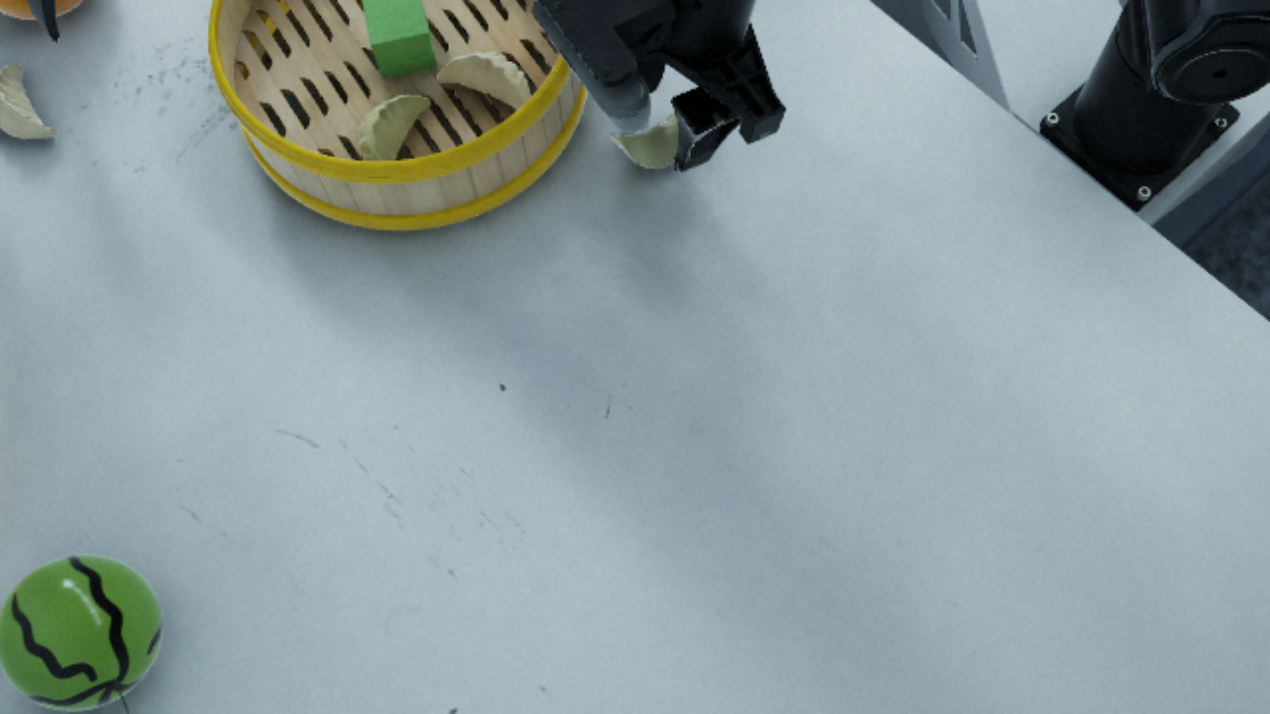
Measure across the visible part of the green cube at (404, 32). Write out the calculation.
Actual size ≈ 3.4 cm
Endpoints: (369, 40), (428, 27)
Size in the image = √((428 − 369)² + (40 − 27)²) = 60 px
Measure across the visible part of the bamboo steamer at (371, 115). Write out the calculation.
Actual size ≈ 19.9 cm
Endpoints: (234, 115), (581, 115)
Size in the image = 581 − 234 = 347 px
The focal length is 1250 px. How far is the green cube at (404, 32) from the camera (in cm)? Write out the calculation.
Depth = focal length × actual size ÷ size in the image = 1250 × 3.4 ÷ 60 = 70.8 cm
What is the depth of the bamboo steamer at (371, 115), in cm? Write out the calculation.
Depth = focal length × actual size ÷ size in the image = 1250 × 19.9 ÷ 347 = 71.7 cm
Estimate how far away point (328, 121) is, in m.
0.741
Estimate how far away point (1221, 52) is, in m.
0.614
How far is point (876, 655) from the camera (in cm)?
63.9
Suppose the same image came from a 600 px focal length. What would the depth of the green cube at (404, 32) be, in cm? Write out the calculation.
Depth = focal length × actual size ÷ size in the image = 600 × 3.4 ÷ 60 = 34.0 cm
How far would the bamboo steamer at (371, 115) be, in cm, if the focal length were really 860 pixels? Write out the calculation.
Depth = focal length × actual size ÷ size in the image = 860 × 19.9 ÷ 347 = 49.3 cm
